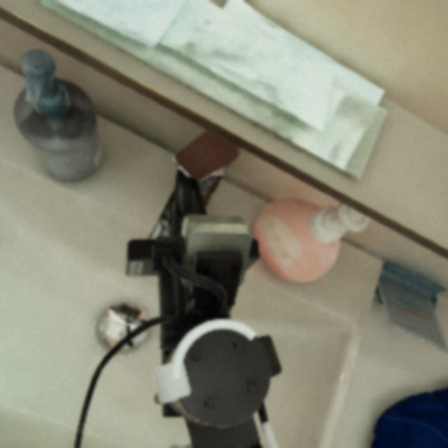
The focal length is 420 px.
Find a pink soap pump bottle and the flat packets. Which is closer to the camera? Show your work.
Pink soap pump bottle: at (273, 235), depth ≈ 49.8 cm
Flat packets: at (307, 89), depth ≈ 30.4 cm
Compare the depths: 30.4 < 49.8
Answer: flat packets
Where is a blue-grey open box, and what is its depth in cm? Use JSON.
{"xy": [428, 285], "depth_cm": 64.8}
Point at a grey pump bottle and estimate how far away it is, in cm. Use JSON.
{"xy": [78, 151], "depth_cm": 42.1}
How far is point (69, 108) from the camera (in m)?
0.392
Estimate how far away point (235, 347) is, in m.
0.245
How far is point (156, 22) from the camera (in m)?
0.281
